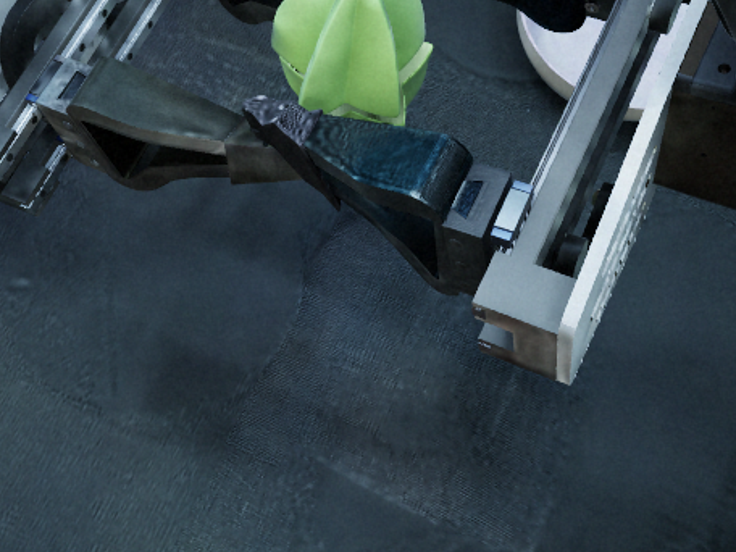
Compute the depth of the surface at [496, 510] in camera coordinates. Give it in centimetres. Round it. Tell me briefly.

41 centimetres from the camera.

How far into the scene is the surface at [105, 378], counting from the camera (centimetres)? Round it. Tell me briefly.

That's 43 centimetres.

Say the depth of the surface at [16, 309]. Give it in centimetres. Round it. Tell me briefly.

Looks like 44 centimetres.

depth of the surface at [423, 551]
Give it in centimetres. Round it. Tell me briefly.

Somewhere near 40 centimetres.

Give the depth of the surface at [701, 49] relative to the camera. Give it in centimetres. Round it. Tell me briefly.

About 22 centimetres.

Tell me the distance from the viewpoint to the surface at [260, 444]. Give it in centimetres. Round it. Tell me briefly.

I'd estimate 42 centimetres.

